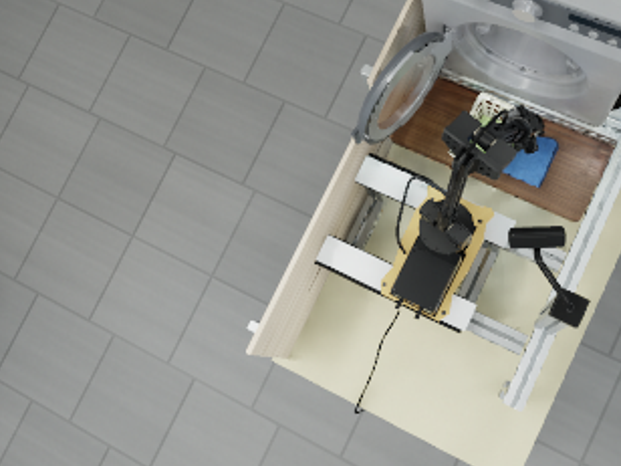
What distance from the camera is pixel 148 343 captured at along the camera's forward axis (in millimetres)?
2604

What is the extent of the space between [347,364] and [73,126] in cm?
149.9

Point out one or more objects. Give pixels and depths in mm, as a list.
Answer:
- washing machine door (390, 97): 1433 mm

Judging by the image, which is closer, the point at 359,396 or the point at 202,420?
the point at 359,396

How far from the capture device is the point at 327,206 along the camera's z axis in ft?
5.029

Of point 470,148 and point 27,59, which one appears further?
point 27,59

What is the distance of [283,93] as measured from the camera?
2662 millimetres

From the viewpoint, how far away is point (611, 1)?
1.188 metres

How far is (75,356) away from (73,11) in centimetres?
119.5

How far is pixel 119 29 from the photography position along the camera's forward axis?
2.816m

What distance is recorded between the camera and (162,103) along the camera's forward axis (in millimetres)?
2738

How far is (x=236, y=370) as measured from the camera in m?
2.536

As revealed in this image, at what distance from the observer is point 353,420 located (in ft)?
8.015

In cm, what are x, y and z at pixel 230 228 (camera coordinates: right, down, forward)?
(-25.5, -1.3, 261.7)

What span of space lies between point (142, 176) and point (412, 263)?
1.425 m

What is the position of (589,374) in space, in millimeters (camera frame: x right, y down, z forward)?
(795, 402, 2340)

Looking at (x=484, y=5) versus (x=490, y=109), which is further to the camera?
(x=490, y=109)

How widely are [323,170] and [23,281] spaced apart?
3.485ft
